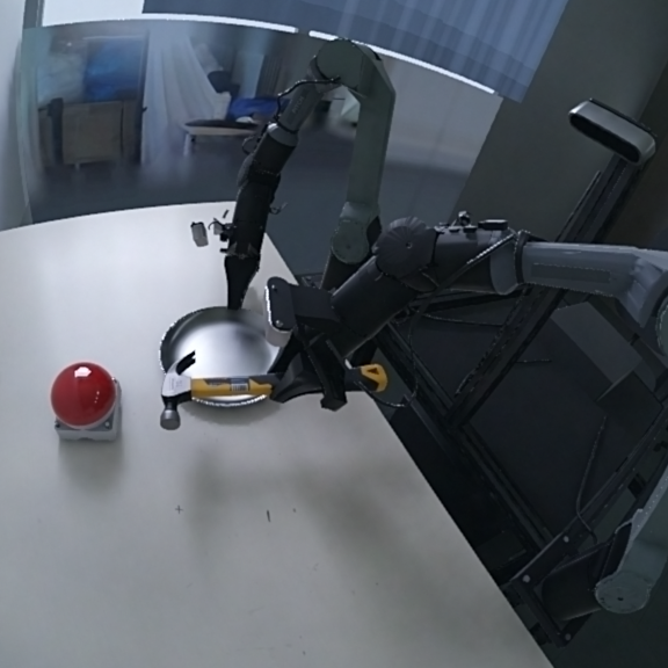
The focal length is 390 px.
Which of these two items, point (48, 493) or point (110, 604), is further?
point (48, 493)

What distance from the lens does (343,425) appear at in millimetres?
536

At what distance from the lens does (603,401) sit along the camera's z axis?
29.04 inches

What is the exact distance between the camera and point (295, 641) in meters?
0.31

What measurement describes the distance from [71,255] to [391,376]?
4.410 ft

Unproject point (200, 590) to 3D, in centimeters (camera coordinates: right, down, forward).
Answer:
(-14.5, 26.5, 33.1)

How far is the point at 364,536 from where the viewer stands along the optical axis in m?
0.42

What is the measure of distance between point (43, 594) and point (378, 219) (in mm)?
709

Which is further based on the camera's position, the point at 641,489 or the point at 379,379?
the point at 641,489

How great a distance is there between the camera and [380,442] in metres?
0.53

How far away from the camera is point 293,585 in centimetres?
36.1

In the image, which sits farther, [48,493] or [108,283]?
[108,283]

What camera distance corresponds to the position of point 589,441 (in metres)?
0.64

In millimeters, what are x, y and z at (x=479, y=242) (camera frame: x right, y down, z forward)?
(114, -73, 289)

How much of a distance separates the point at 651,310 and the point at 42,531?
0.60 meters

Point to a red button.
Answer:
(80, 411)

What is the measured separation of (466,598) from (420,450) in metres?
0.51

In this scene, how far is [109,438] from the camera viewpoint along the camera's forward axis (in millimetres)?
424
